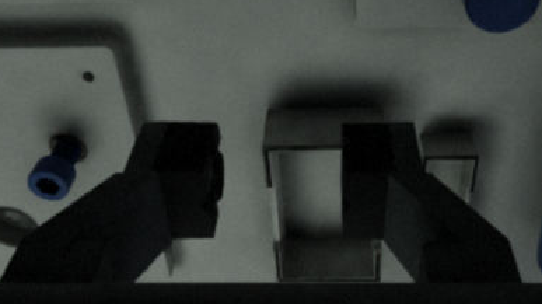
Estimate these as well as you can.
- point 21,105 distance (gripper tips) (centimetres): 11
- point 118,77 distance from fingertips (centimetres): 8
